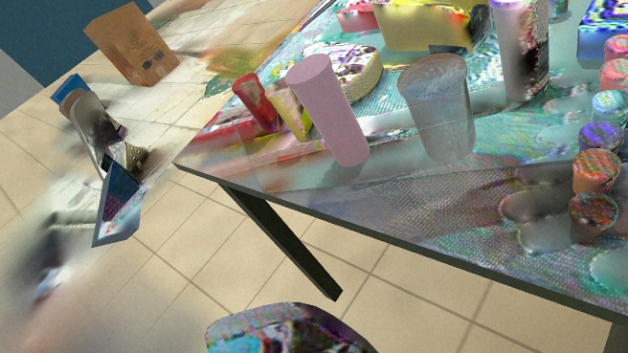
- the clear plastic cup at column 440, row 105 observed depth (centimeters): 34.8
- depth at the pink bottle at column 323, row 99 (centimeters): 40.4
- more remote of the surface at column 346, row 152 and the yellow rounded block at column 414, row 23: yellow rounded block at column 414, row 23
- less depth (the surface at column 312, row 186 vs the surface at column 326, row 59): surface at column 326, row 59
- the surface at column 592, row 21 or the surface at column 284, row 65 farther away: surface at column 284, row 65
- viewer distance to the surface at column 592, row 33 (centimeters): 38.5
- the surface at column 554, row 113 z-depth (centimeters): 38.0
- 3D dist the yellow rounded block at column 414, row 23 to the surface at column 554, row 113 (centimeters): 25.2
